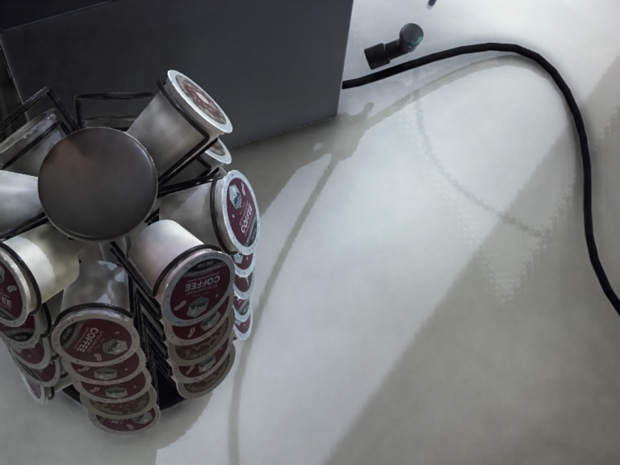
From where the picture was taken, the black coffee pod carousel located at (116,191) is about 1.00 m away.
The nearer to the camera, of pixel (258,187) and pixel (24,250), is pixel (24,250).
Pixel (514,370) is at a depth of 1.33 m.
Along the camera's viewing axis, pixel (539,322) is 1.34 m out.
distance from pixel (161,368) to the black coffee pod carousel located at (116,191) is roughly 0.27 m
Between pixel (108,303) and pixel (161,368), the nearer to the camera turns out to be pixel (108,303).
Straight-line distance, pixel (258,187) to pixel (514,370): 0.23 m.
